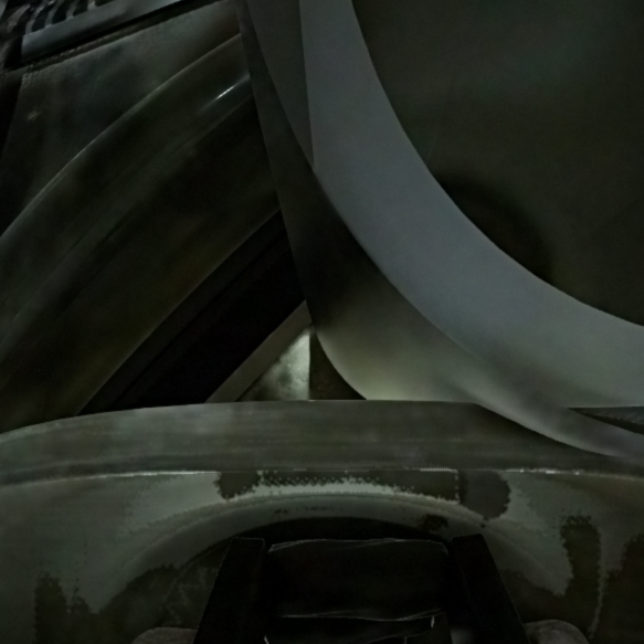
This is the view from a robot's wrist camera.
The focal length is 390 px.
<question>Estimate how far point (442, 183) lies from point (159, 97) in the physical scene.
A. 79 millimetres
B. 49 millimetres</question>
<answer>A</answer>
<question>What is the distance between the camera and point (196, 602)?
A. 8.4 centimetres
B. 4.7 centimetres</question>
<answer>A</answer>
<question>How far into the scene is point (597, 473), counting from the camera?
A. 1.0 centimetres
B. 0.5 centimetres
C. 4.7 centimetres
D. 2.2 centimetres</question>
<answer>D</answer>
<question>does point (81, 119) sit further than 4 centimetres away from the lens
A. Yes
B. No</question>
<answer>A</answer>
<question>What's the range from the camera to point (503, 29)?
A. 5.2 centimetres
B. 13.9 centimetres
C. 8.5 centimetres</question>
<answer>A</answer>
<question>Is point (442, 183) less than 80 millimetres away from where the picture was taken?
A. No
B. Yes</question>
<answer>A</answer>
